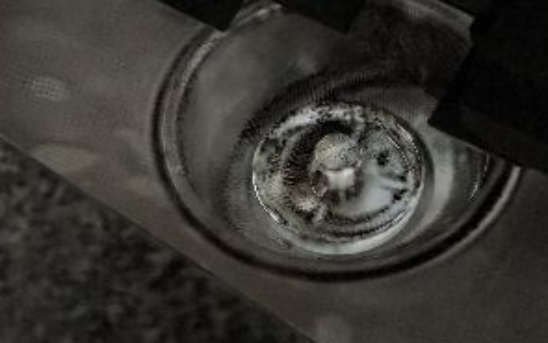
1. For this image, determine the depth of point (298, 273). A rough figure will do. Tell me briefly.
Depth: 42 in.
2. The drain basket seen at (318, 182) — depth? A rough figure will do. Tell me briefly.
About 44 in from the camera.
3. Given 70 in, is point (331, 82) nearer the camera than that? Write 1 for yes and 0 for no.
1
4. Quick one: depth of point (153, 134)? A rough figure will do. Answer in a sentence.
The camera is 43 in from point (153, 134).
5. What distance is point (264, 10) from the camera at? A rough figure will do. Answer in a sentence.
I'd estimate 44 in.
6. How far back from the lens is point (264, 115)? A rough figure will do. Tell me briefly.
Roughly 44 in from the viewpoint.
